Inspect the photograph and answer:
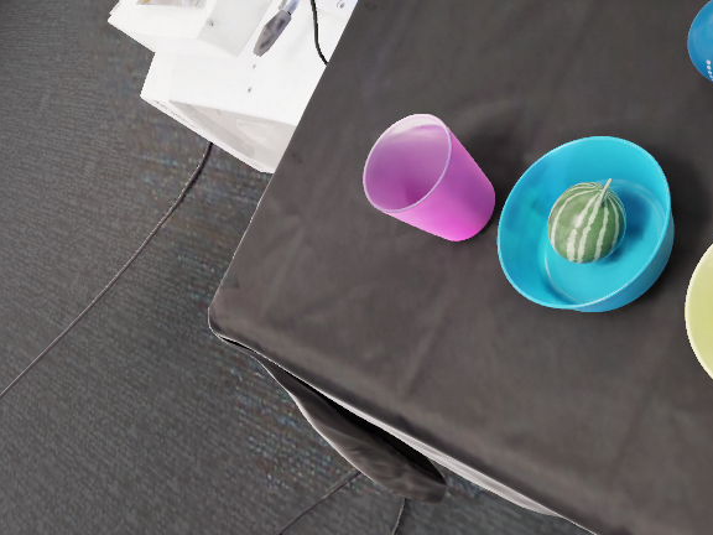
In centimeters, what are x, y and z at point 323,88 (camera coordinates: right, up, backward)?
(-3.3, 17.8, -82.0)

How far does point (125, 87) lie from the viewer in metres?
2.305

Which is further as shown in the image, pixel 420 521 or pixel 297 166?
pixel 420 521

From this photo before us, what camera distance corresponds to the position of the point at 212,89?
118.1 centimetres

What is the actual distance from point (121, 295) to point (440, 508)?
103.6 cm

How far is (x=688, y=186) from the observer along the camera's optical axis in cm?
54.1

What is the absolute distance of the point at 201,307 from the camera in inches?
68.41

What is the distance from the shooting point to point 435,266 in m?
0.650

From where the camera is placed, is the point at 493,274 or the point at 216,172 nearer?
the point at 493,274

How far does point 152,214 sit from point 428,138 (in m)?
1.467

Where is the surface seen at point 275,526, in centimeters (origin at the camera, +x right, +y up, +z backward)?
(-13.8, -44.0, -139.7)

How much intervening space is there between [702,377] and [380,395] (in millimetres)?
241

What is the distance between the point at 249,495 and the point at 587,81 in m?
1.064

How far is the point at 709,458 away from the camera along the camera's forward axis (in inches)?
18.65

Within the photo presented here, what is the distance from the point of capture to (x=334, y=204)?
2.458 ft

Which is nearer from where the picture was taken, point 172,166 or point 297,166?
point 297,166

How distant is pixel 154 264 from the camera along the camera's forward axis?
75.00 inches
